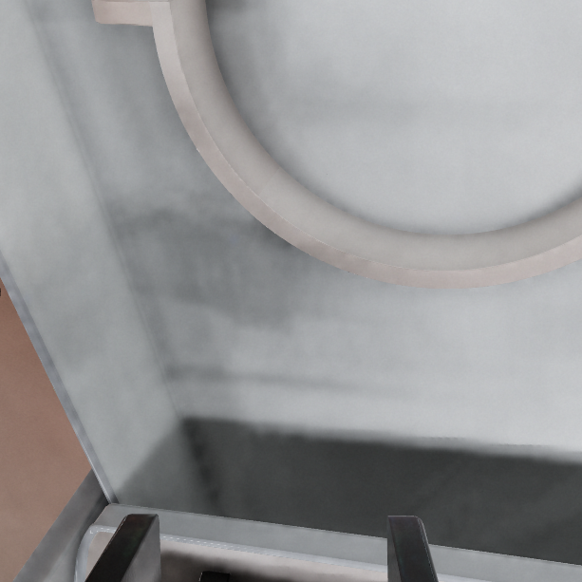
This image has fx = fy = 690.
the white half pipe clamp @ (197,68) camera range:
8.6 inches.
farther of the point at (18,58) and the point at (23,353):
The point at (23,353).
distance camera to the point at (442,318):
10.3 inches.
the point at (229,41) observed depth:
8.8 inches.
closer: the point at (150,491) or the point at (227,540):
The point at (227,540).
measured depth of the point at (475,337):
10.3 inches.
